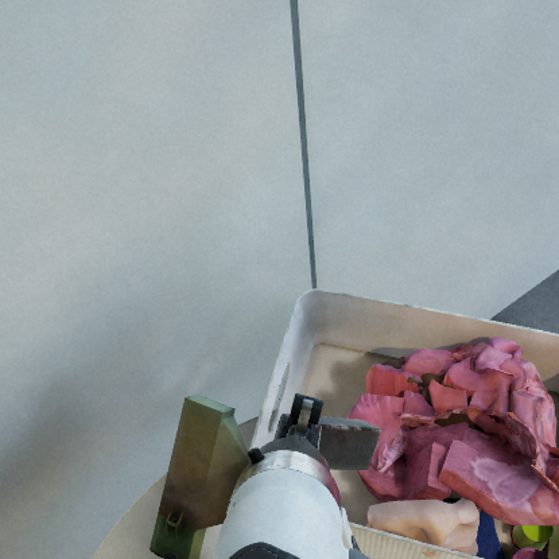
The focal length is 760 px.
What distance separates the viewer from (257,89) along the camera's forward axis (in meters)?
0.984

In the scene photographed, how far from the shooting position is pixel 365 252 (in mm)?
1522

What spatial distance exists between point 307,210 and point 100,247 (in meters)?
0.402

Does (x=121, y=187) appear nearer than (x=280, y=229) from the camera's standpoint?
Yes

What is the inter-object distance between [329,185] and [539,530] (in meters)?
0.595

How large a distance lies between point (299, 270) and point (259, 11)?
0.595m

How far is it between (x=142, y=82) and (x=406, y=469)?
0.564 meters

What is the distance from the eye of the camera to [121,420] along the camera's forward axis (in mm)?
1384

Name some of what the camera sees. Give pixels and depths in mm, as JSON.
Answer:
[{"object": "pink cloth", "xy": [474, 461], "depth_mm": 890}]

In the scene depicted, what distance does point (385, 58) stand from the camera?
1.114 meters

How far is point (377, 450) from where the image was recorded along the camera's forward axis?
0.917m

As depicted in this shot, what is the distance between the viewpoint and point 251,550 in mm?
467

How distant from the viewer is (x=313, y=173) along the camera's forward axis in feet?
3.951

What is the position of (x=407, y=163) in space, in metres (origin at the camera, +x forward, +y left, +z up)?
(1.374, -0.221, 0.206)

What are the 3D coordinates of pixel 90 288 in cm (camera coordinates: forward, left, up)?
(105.4, 26.8, -1.3)

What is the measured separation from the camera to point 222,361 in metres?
1.470
